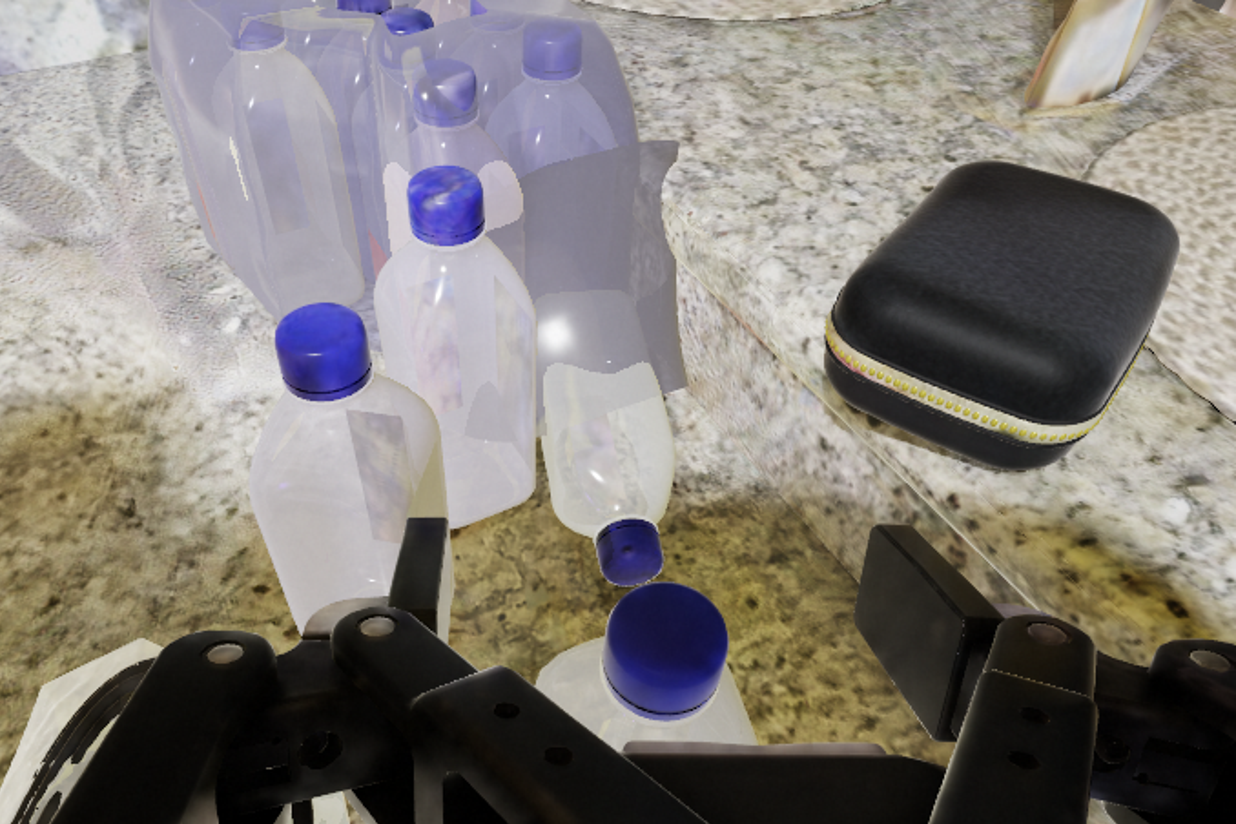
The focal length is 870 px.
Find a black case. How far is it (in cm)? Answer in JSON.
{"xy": [1027, 268], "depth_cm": 31.8}
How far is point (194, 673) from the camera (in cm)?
10.3
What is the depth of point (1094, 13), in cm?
49.3
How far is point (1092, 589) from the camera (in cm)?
30.9
